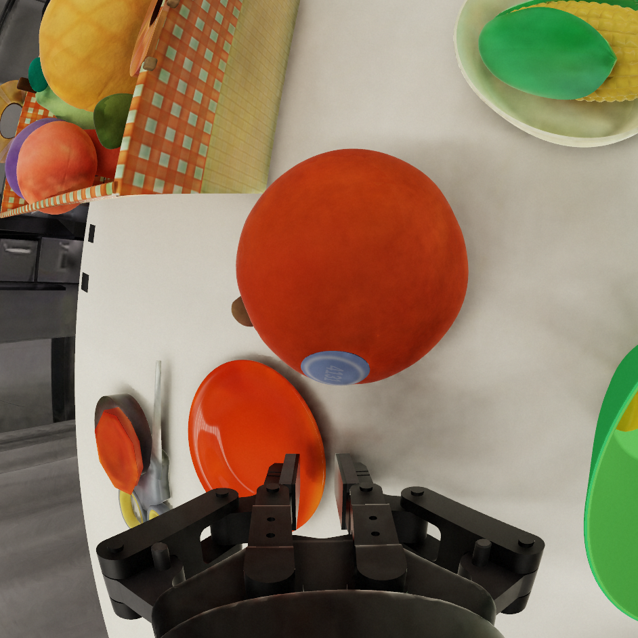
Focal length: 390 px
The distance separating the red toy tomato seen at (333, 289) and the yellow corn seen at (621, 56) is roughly 0.11 m.
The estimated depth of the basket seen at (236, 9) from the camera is 0.14 m.
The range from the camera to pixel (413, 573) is 0.08 m.
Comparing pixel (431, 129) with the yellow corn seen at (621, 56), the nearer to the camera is the yellow corn seen at (621, 56).
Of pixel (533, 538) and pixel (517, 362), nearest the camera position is pixel (533, 538).
